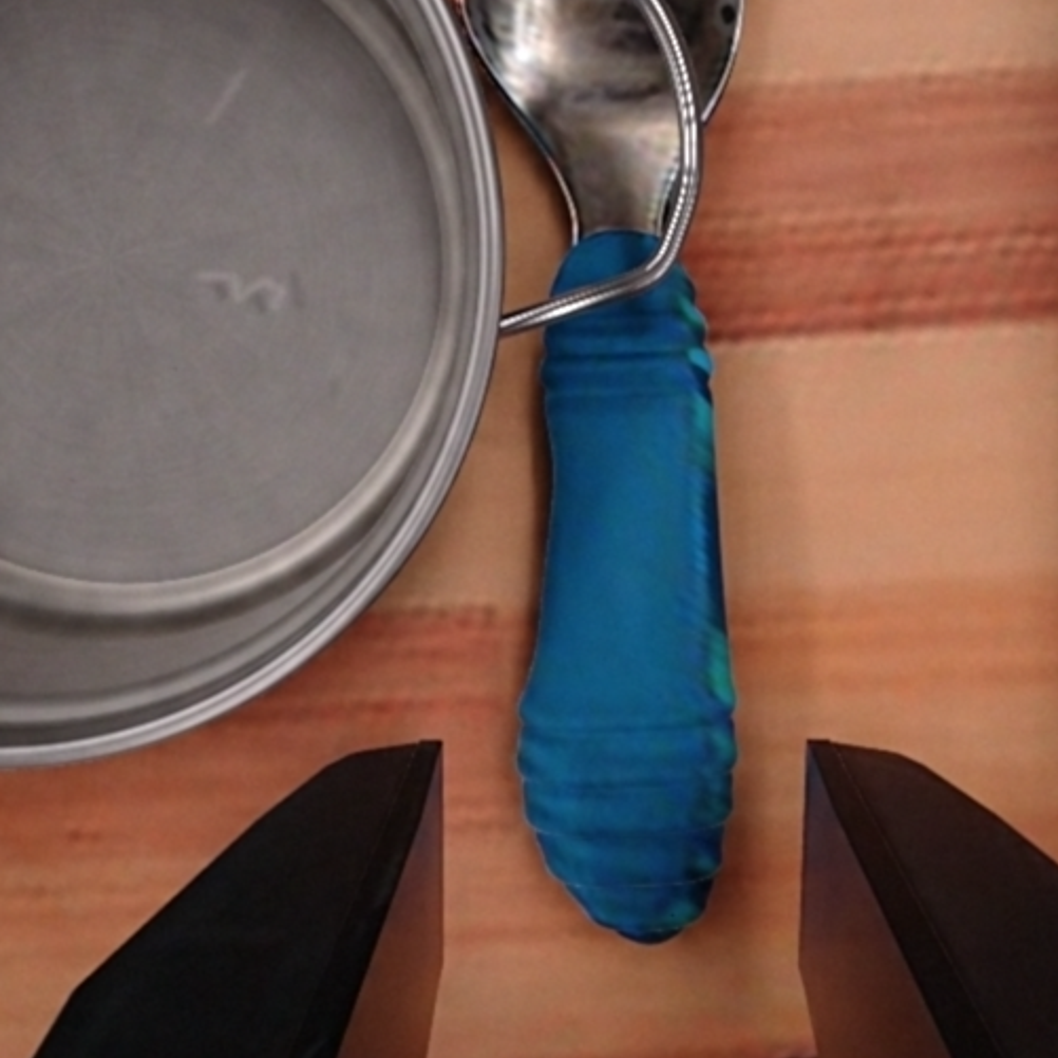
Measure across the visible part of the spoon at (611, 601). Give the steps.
Real size ≈ 2.1 cm
Endpoints: (540, 601), (725, 601)
Size in pixels = 725 - 540 = 185 px
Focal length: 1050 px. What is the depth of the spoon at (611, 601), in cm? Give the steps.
Depth = focal length · real size / size in pixels = 1050 · 2.1 / 185 = 11.9 cm
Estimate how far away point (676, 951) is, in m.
0.14
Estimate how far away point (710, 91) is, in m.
0.12
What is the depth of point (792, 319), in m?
0.13
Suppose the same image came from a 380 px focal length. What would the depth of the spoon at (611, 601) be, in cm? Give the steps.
Depth = focal length · real size / size in pixels = 380 · 2.1 / 185 = 4.3 cm
